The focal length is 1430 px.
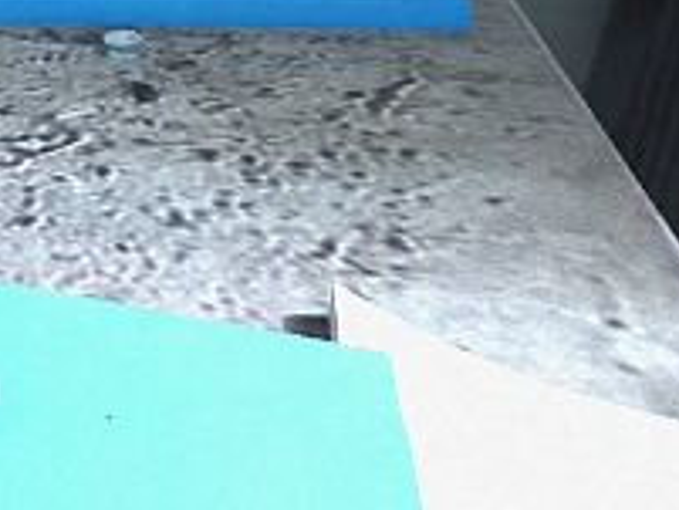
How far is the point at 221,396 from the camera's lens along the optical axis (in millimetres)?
413

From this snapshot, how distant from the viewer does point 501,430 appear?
0.468 m

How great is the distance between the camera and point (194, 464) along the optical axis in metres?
0.380

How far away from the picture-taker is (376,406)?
431 mm

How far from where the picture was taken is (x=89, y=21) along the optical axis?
80.3cm

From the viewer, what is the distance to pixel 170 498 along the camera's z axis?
1.194 ft

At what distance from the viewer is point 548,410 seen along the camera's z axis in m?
0.484
